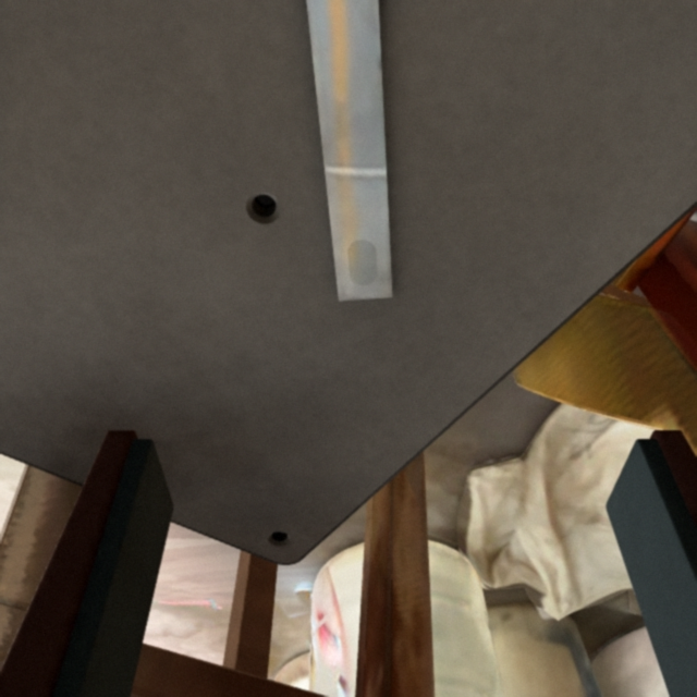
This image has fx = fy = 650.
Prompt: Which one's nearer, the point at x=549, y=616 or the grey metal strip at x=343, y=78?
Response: The grey metal strip at x=343, y=78.

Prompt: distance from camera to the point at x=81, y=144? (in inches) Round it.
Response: 9 in.

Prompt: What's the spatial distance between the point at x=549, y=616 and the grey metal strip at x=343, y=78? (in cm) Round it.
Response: 108 cm.

